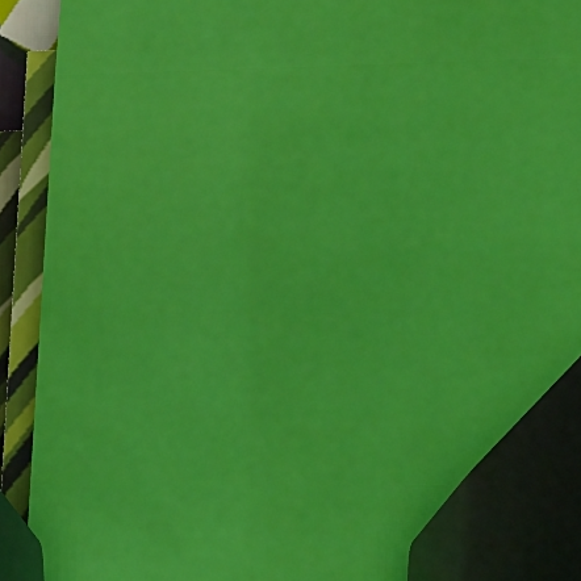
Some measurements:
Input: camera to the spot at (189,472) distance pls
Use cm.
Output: 9.0 cm
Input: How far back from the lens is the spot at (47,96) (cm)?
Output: 10.3 cm
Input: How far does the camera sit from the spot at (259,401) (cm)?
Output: 9.2 cm
